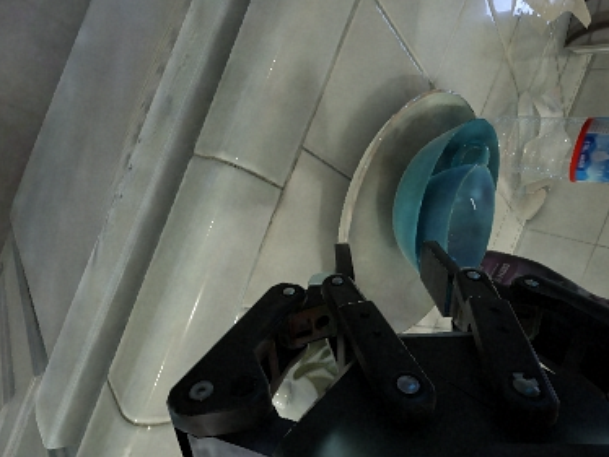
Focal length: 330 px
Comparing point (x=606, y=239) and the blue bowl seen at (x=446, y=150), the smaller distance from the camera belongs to the blue bowl seen at (x=446, y=150).
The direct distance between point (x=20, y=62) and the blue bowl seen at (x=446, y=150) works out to 96.7 cm.
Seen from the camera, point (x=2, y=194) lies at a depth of 83.4 cm.
